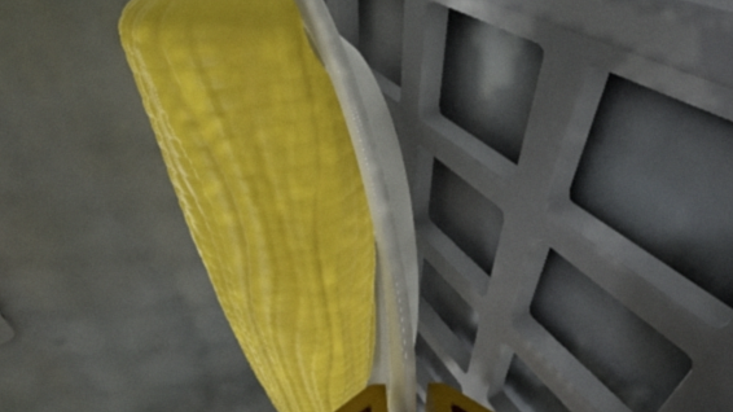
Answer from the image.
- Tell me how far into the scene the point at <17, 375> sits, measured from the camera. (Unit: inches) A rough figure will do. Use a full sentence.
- Seen from the camera, the point at <17, 375> lies at a depth of 9 inches.
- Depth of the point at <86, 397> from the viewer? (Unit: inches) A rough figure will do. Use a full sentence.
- The distance from the camera to the point at <86, 397> is 10 inches.
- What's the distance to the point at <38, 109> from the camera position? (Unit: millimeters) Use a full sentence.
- Relative to the camera, the point at <38, 109> sits at a depth of 176 millimeters.
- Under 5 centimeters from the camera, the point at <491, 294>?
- no
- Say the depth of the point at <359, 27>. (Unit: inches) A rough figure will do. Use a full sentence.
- From the lens, the point at <359, 27> is about 5 inches away.
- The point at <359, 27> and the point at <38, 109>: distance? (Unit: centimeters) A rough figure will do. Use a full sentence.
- A straight line from the point at <359, 27> to the point at <38, 109> would be 13 centimeters long.
